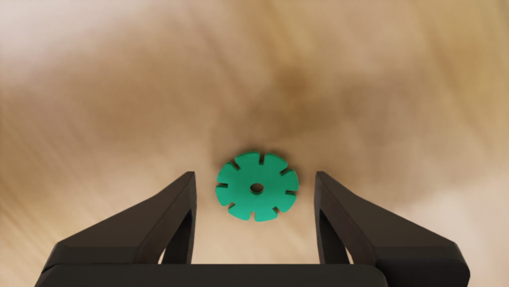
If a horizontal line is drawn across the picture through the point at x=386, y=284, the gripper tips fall above it.
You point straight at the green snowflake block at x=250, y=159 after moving 0.2 centimeters left and 0.2 centimeters up.
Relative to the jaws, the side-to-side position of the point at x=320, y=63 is 2.3 centimeters right.
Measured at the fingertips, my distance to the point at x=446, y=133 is 7.5 centimeters.
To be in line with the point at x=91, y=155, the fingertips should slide 6.4 centimeters left.
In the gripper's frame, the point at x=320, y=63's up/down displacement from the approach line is 4.0 centimeters up.
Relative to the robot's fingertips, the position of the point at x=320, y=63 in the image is higher.
